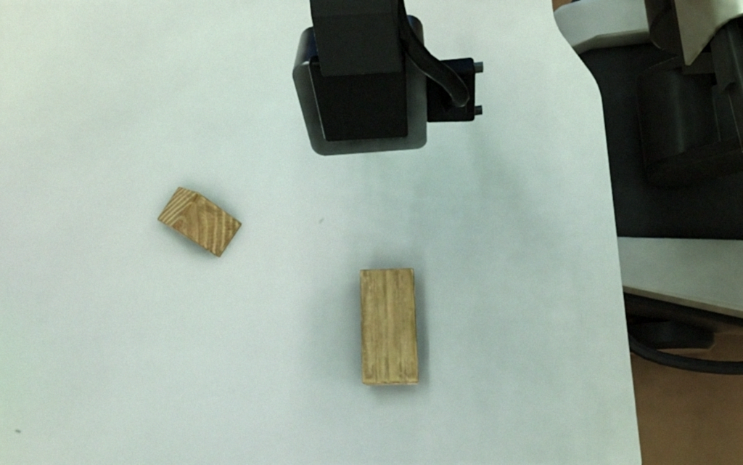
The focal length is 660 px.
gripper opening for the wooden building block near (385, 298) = 2.9 centimeters
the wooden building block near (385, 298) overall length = 6.1 centimeters
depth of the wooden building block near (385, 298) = 35.2 centimeters
